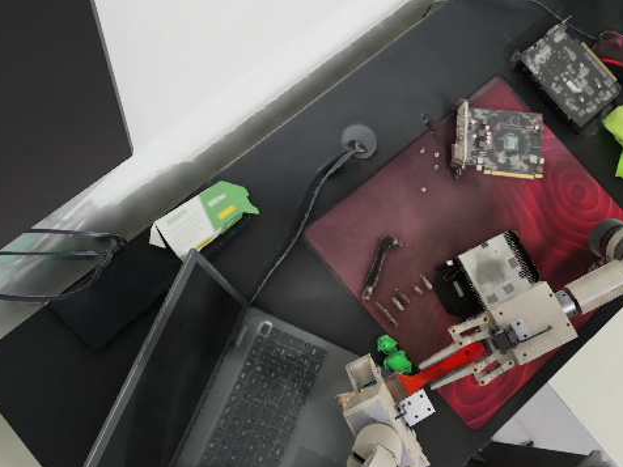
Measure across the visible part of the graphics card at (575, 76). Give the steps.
Real span ~ 11.5 cm
Opposite edges: (542, 101), (599, 59)
Span in pixels = sqrt((599 - 542)**2 + (101 - 59)**2) = 71 px
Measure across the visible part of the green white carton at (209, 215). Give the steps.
Real span ~ 15.3 cm
Opposite edges: (160, 247), (247, 191)
Span in pixels = sqrt((247 - 160)**2 + (247 - 191)**2) = 103 px
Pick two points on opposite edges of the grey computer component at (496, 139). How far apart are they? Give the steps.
Real span ~ 11.1 cm
Opposite edges: (496, 110), (496, 175)
Span in pixels = 175 - 110 = 65 px
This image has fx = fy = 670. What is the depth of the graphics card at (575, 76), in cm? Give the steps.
Depth = focal length * real span / span in pixels = 670 * 11.5 / 71 = 108.5 cm
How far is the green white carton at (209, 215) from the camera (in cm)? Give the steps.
Depth = focal length * real span / span in pixels = 670 * 15.3 / 103 = 99.5 cm
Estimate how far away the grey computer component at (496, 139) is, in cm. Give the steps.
Depth = focal length * real span / span in pixels = 670 * 11.1 / 65 = 114.4 cm
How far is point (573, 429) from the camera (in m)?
1.512
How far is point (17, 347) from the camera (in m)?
0.960
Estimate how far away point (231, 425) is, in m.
0.956
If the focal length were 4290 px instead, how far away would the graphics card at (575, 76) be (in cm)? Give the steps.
Depth = focal length * real span / span in pixels = 4290 * 11.5 / 71 = 694.9 cm
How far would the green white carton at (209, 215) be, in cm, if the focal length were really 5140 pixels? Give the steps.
Depth = focal length * real span / span in pixels = 5140 * 15.3 / 103 = 763.5 cm
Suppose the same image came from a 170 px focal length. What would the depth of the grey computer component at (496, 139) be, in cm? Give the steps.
Depth = focal length * real span / span in pixels = 170 * 11.1 / 65 = 29.0 cm
